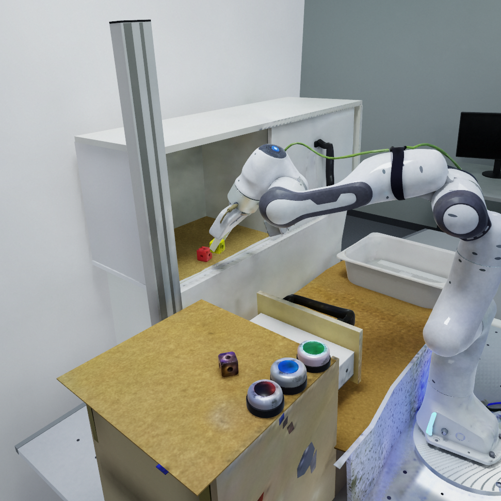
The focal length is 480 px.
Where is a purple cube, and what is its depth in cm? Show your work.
Pixel: (228, 370)
Edge pixels: (226, 352), (230, 376)
Span in the image = √((230 − 226)² + (376 − 352)²) = 24 px
Physical span ≈ 4.7 cm
Distance from the camera = focal length × physical span / span in the image = 480 × 4.7 / 24 = 94.0 cm
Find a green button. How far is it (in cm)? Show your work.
Pixel: (315, 362)
Edge pixels: (296, 356), (330, 356)
Span in the image = 330 − 296 = 34 px
Physical span ≈ 6.9 cm
Distance from the camera = focal length × physical span / span in the image = 480 × 6.9 / 34 = 97.4 cm
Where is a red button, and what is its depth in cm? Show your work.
Pixel: (256, 406)
Edge pixels: (245, 398), (284, 398)
Span in the image = 284 − 245 = 39 px
Physical span ≈ 7.0 cm
Distance from the camera = focal length × physical span / span in the image = 480 × 7.0 / 39 = 86.2 cm
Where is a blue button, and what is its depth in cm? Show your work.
Pixel: (294, 384)
Edge pixels: (288, 357), (288, 395)
Span in the image = 395 − 357 = 38 px
Physical span ≈ 7.4 cm
Distance from the camera = focal length × physical span / span in the image = 480 × 7.4 / 38 = 93.5 cm
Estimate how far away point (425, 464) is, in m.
1.251
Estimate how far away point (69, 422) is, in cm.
146.6
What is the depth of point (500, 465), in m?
1.223
